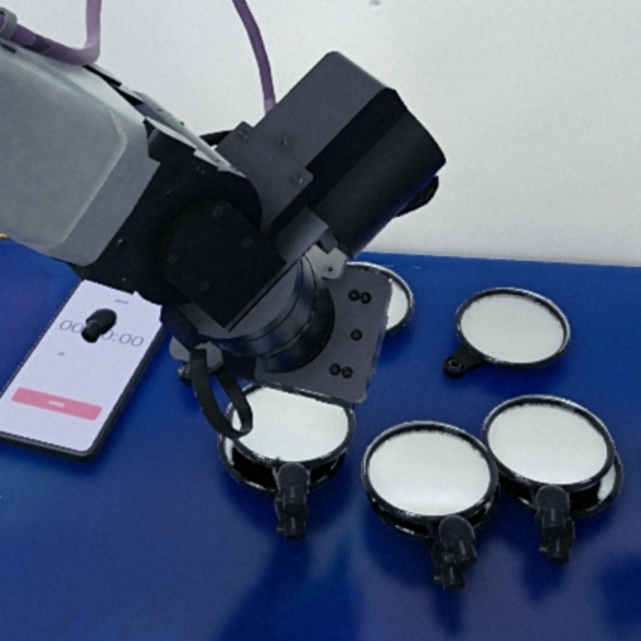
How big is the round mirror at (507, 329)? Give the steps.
Real size ~ 8.0 cm
Opposite edges: (458, 335), (567, 322)
Size in the image = sqrt((567 - 458)**2 + (335 - 322)**2) = 110 px
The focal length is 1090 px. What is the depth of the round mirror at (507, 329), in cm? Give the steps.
Depth = focal length * real size / size in the image = 1090 * 8.0 / 110 = 79.3 cm
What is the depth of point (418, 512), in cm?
61.9
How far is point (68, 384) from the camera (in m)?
0.718
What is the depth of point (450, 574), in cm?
60.4
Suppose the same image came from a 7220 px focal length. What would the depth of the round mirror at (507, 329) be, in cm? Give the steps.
Depth = focal length * real size / size in the image = 7220 * 8.0 / 110 = 525.1 cm
